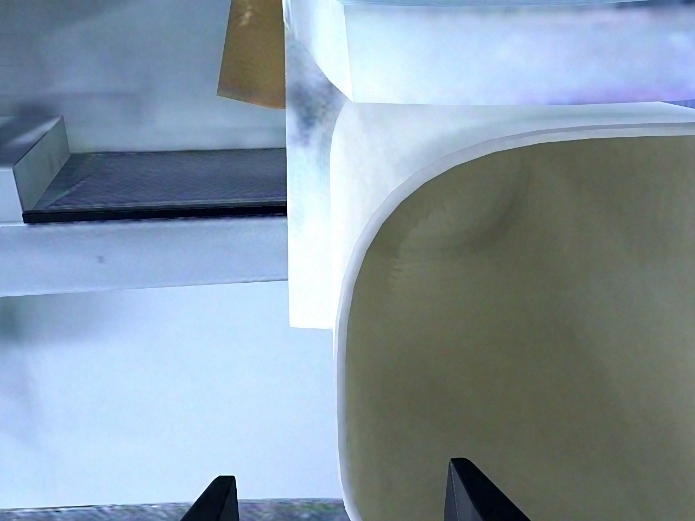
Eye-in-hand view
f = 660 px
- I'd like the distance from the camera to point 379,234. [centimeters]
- 29 centimeters
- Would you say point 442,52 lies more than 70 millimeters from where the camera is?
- yes
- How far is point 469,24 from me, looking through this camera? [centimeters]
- 11 centimeters
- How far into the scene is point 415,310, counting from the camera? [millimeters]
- 252 millimeters
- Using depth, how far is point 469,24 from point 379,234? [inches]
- 7 inches
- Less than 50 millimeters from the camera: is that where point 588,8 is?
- no
